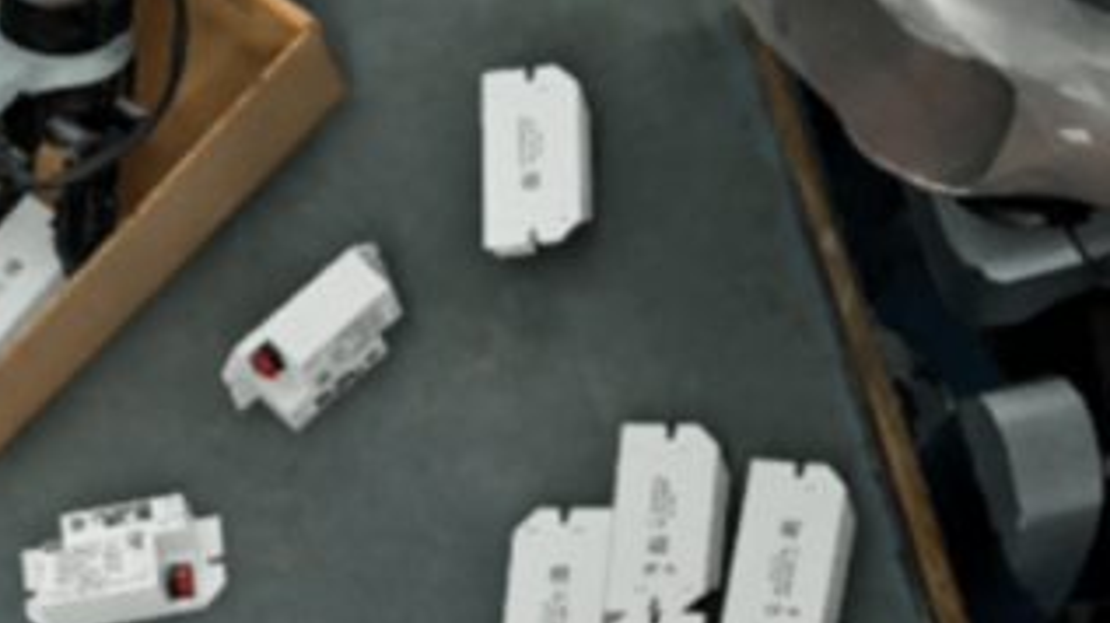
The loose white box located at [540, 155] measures 0.04 meters across.
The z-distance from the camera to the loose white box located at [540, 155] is 3.02 meters.
